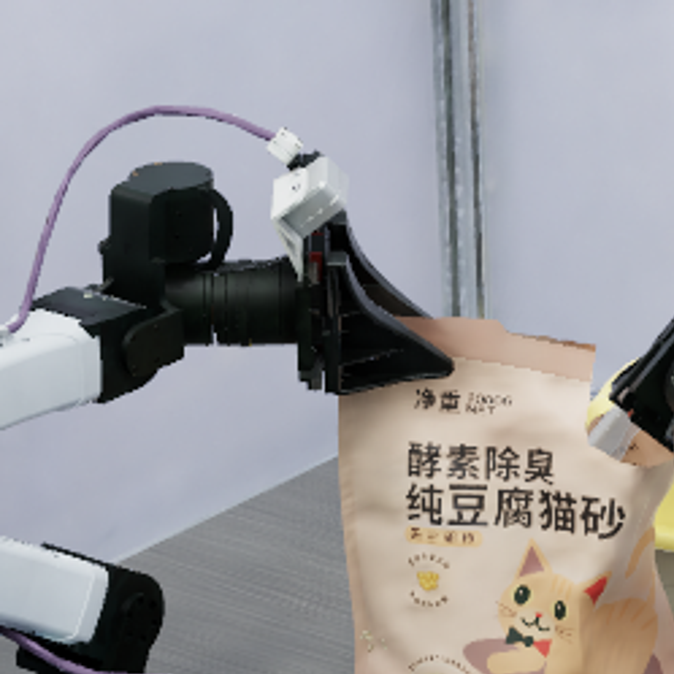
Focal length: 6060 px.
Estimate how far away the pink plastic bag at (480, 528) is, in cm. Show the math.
Real size ≈ 21.4 cm
Edges: (343, 534), (654, 521)
Size in pixels = sqrt((654 - 343)^2 + (534 - 521)^2) = 311 px
Distance = focal length * real size / size in pixels = 6060 * 21.4 / 311 = 417.0 cm
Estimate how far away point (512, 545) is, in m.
4.103
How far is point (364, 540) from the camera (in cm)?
412.2
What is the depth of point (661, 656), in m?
4.176
